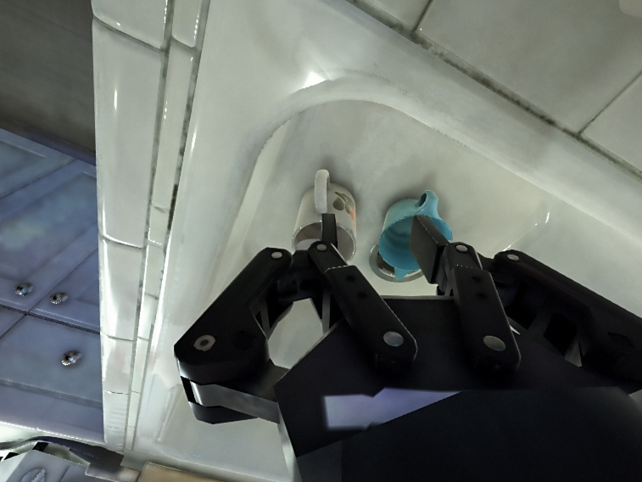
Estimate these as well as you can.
Q: From the camera's point of view, is the spot at pixel (477, 34) or the spot at pixel (29, 330) farther away?
A: The spot at pixel (29, 330).
Q: Would you say the spot at pixel (150, 288) is behind the spot at pixel (13, 250), depth-wise, from the camera's view? (Y/N)
A: N.
Q: Order the spot at pixel (29, 258) and the spot at pixel (59, 472) by distance to the camera: which is closest?
A: The spot at pixel (59, 472).
Q: Compute the norm of the vector from the spot at pixel (150, 288) to the spot at pixel (13, 250). Report lengths in cm.
A: 81.6 centimeters.
Q: Camera-to-spot at pixel (103, 473) range in cm?
A: 58.3 centimeters.
Q: Let me check the distance from the spot at pixel (477, 34) to the spot at pixel (103, 473). Report lengths in cm.
A: 87.9 centimeters.
